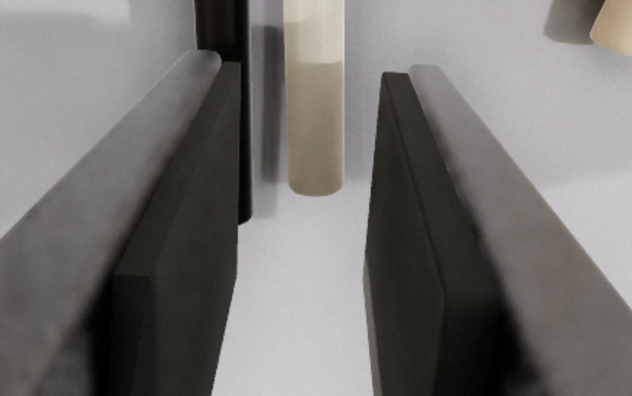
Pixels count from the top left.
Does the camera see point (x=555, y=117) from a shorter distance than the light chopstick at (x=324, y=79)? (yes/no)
no
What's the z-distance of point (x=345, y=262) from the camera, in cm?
12.3 cm
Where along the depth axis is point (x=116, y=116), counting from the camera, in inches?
4.5 in
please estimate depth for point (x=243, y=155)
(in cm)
10.3 cm
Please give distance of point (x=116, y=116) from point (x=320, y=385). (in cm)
5.7 cm
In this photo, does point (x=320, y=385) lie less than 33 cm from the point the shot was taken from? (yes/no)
yes
